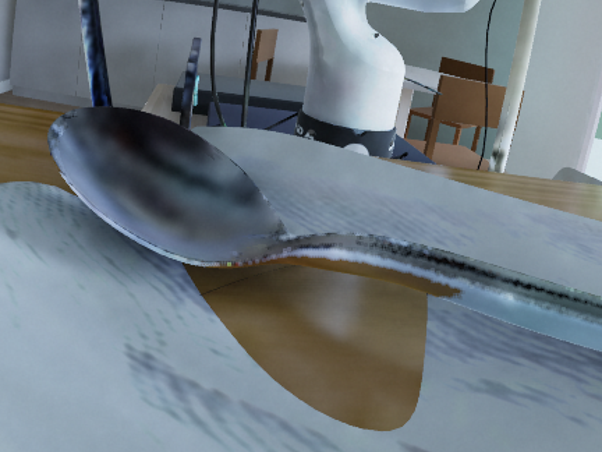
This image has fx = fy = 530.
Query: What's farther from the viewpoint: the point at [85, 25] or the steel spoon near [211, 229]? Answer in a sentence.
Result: My answer is the point at [85, 25].
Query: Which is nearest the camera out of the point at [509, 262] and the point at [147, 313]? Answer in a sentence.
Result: The point at [147, 313] is in front.
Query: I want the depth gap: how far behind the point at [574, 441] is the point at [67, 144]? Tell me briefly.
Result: 3.3 cm behind.
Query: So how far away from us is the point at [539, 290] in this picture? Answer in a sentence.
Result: The depth is 6.8 cm.
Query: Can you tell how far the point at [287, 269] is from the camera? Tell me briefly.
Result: 9.3 cm, roughly.
